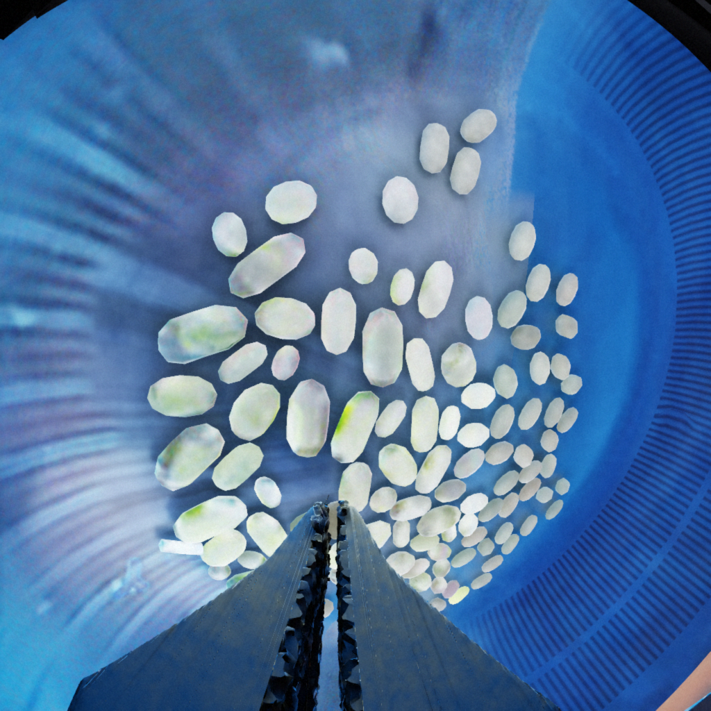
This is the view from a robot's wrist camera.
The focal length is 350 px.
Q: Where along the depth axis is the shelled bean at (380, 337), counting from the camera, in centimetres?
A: 8.6cm
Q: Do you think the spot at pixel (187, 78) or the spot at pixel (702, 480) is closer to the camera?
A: the spot at pixel (187, 78)
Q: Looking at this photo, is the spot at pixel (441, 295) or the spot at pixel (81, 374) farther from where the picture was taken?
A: the spot at pixel (441, 295)
